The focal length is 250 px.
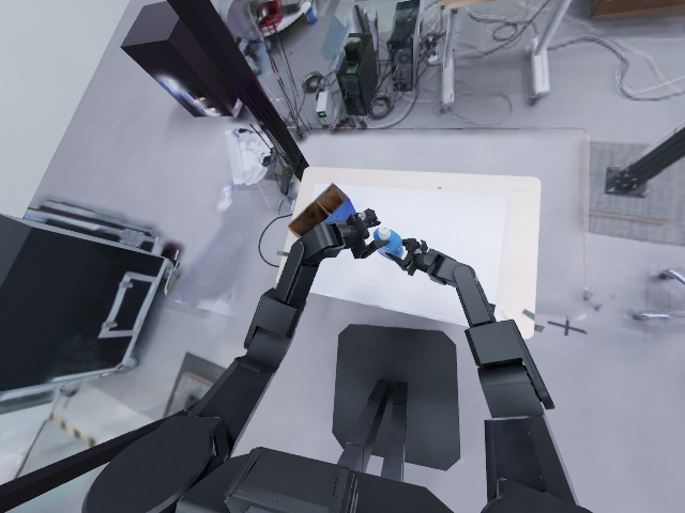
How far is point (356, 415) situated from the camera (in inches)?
49.43

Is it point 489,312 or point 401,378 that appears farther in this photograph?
point 401,378

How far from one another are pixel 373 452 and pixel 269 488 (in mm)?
1304

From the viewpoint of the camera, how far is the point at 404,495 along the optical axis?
0.26 m

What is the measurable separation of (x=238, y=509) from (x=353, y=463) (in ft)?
1.50

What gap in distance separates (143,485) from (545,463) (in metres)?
0.45

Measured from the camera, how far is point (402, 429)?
2.343ft

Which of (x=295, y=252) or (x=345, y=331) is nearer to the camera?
(x=295, y=252)

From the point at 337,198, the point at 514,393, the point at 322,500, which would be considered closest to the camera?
the point at 322,500

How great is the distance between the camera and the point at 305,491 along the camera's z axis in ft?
0.57

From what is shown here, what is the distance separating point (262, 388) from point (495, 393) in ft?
1.48

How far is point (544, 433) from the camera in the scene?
0.34 meters

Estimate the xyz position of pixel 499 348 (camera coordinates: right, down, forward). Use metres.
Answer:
(0.325, 0.192, 0.512)

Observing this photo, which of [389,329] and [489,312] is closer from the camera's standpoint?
[489,312]

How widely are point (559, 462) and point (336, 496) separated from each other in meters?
0.31

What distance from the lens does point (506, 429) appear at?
0.35 meters

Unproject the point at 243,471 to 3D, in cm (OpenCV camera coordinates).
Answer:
(-7.6, 16.6, 19.0)

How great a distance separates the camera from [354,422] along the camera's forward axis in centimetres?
125.0

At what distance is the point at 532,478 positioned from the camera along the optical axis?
27.1 centimetres

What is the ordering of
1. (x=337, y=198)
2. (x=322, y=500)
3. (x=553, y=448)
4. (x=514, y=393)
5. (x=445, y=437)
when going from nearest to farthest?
(x=322, y=500)
(x=553, y=448)
(x=514, y=393)
(x=337, y=198)
(x=445, y=437)

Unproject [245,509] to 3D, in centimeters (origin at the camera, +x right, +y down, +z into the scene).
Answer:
(-6.9, 18.0, 17.6)

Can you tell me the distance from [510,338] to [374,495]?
408mm

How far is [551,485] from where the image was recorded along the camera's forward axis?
26.3 centimetres
